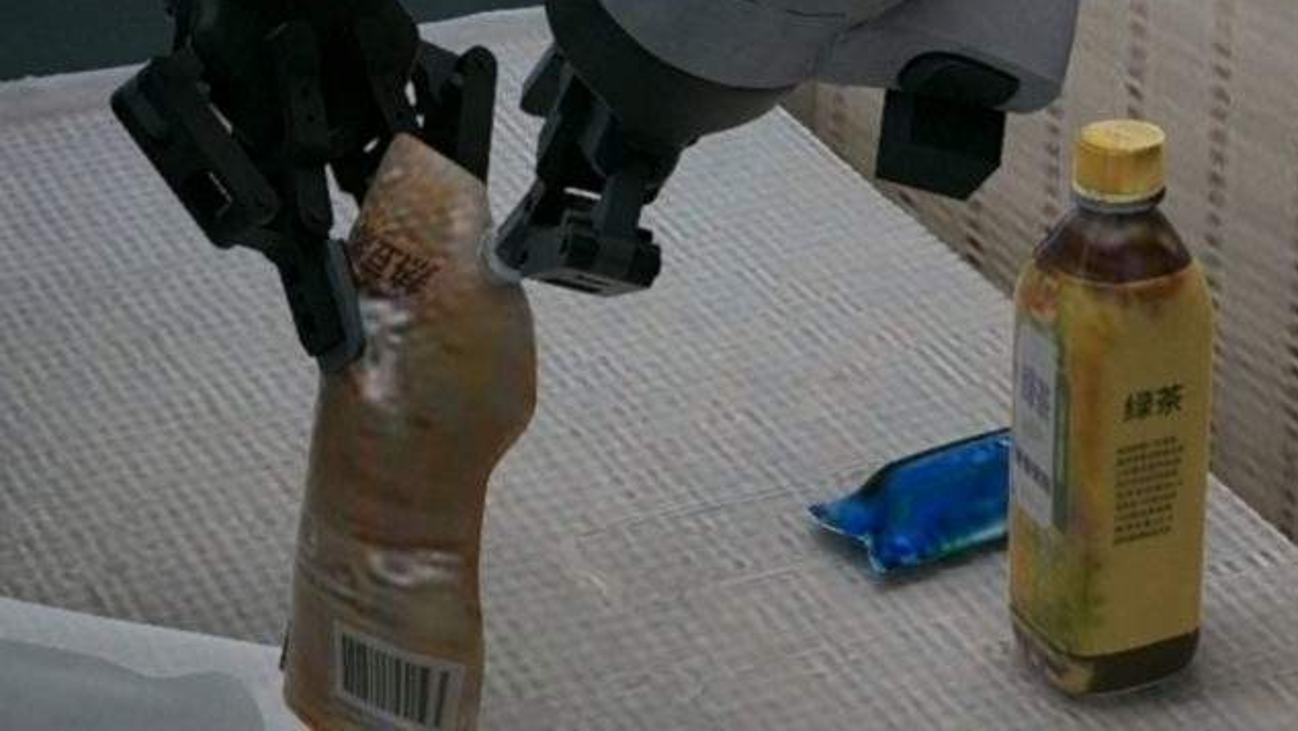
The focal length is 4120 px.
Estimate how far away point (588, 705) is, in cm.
146.1
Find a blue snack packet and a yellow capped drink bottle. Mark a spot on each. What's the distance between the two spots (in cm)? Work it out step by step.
Blue snack packet: at (936, 504), depth ≈ 155.8 cm
Yellow capped drink bottle: at (1088, 533), depth ≈ 143.9 cm
Offset in the image plane ≈ 5.6 cm
Depth offset = 155.8 - 143.9 = 11.9 cm
Total distance = sqrt(offset in the image plane^2 + depth offset^2) = sqrt(5.6^2 + 11.9^2) = 13.2 cm
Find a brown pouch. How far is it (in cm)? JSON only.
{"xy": [410, 484], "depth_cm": 124.3}
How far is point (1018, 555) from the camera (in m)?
1.478
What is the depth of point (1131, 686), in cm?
147.2
